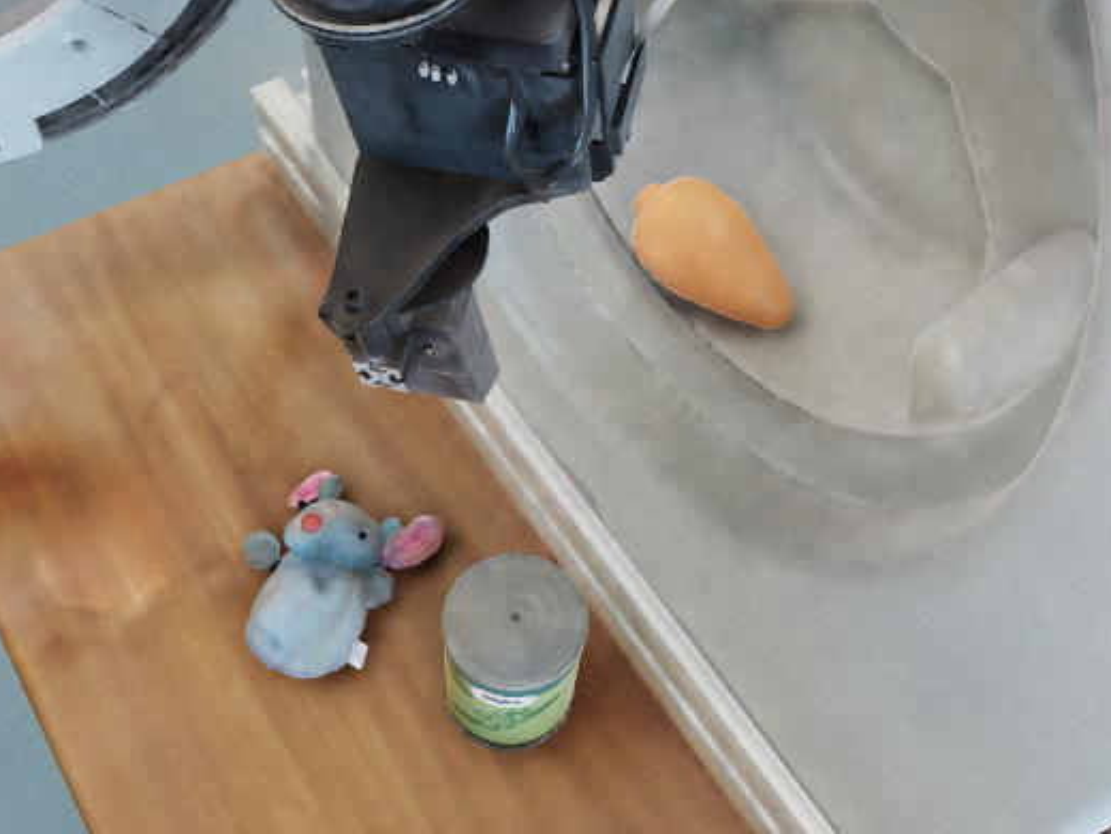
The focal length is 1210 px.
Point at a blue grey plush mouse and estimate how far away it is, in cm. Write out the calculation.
Position in the image: (302, 616)
Edge pixels: (264, 662), (362, 511)
Size in the image = √((362 - 264)² + (662 - 511)²) = 180 px
Physical size ≈ 5.8 cm
Distance from the camera = focal length × physical size / size in the image = 1210 × 5.8 / 180 = 39.0 cm
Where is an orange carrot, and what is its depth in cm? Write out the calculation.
Position in the image: (665, 240)
Edge pixels: (643, 188), (779, 324)
Size in the image = √((779 - 643)² + (324 - 188)²) = 192 px
Physical size ≈ 5.8 cm
Distance from the camera = focal length × physical size / size in the image = 1210 × 5.8 / 192 = 36.6 cm
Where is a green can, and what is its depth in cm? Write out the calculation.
Position in the image: (520, 608)
Edge pixels: (444, 651), (581, 651)
Size in the image = 581 - 444 = 137 px
Physical size ≈ 4.0 cm
Distance from the camera = focal length × physical size / size in the image = 1210 × 4.0 / 137 = 35.3 cm
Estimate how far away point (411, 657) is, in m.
0.408
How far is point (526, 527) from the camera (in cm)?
44.0
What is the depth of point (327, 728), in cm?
39.1
